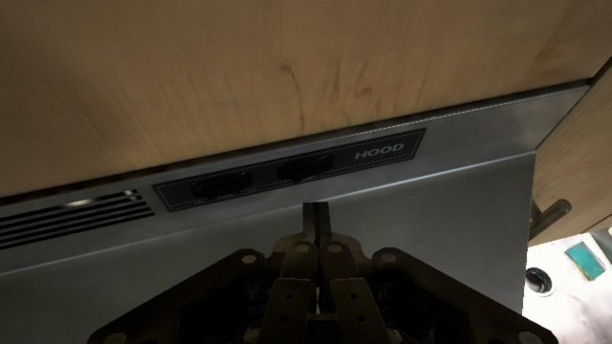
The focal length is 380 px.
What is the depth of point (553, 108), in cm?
22.3
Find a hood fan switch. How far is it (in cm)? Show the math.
Location: (214, 193)
Endpoints: (204, 193), (238, 186)
Size in the image = √((238 − 204)² + (193 − 186)²) = 35 px
True size ≈ 1.8 cm
Depth = focal length × true size ÷ size in the image = 380 × 1.8 ÷ 35 = 19.5 cm
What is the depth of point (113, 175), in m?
0.18
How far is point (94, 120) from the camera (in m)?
0.15
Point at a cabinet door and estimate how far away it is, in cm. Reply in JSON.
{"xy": [603, 223], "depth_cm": 54.4}
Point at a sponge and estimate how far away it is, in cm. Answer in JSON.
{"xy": [584, 254], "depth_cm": 128.9}
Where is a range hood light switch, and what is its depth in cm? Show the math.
Location: (300, 174)
Endpoints: (291, 176), (324, 169)
Size in the image = √((324 − 291)² + (176 − 169)²) = 34 px
True size ≈ 1.9 cm
Depth = focal length × true size ÷ size in the image = 380 × 1.9 ÷ 34 = 21.2 cm
